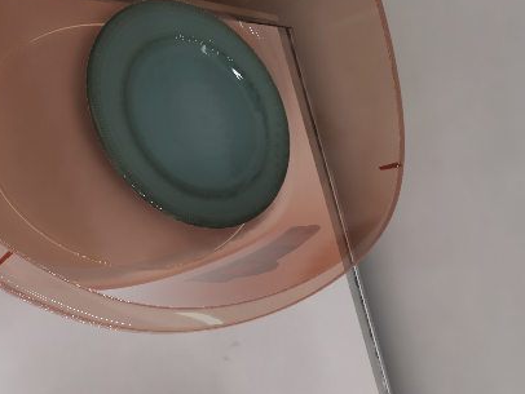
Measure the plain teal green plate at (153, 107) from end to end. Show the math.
Actual size ≈ 22.4 cm
Edge pixels: (132, 4), (242, 223)
Size in the image = √((242 − 132)² + (223 − 4)²) = 245 px
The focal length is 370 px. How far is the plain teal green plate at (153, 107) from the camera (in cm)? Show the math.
Distance from the camera = focal length × actual size / size in the image = 370 × 22.4 / 245 = 33.8 cm
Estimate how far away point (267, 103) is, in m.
0.452
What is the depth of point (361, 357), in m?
0.572
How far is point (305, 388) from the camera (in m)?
0.472
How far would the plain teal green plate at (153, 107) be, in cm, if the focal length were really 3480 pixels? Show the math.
Distance from the camera = focal length × actual size / size in the image = 3480 × 22.4 / 245 = 318.2 cm
